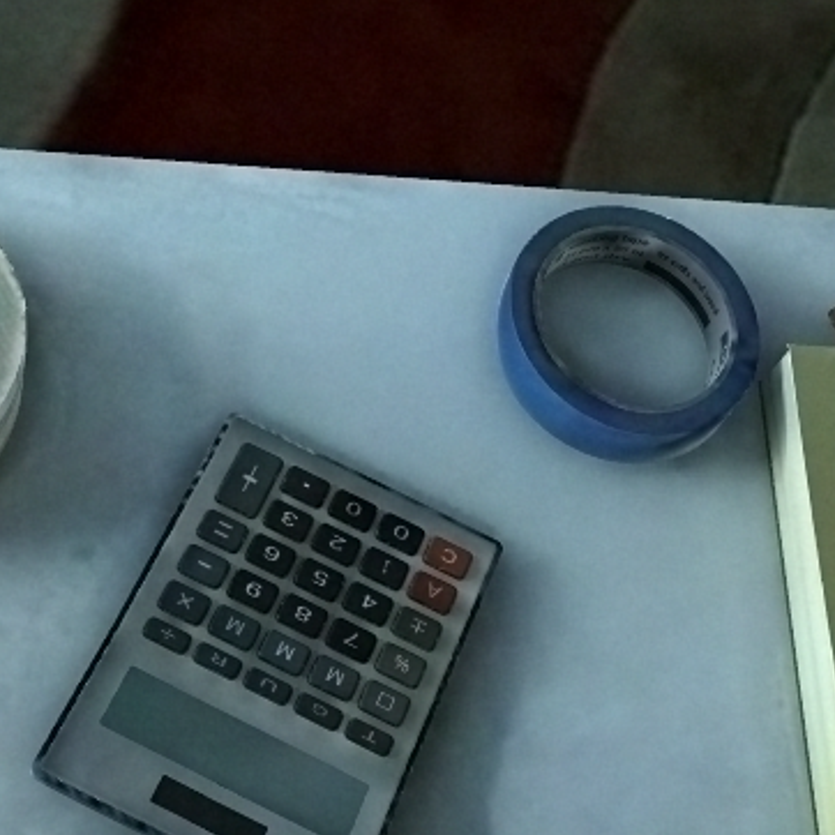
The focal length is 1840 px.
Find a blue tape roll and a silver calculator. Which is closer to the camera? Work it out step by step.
Blue tape roll: pixel (596, 418), depth: about 64.1 cm
Silver calculator: pixel (211, 736), depth: about 56.0 cm
Compare the depths: 56.0 < 64.1
Closer: silver calculator
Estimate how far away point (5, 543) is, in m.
0.598
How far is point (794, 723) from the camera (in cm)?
62.3
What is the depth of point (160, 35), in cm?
121.0
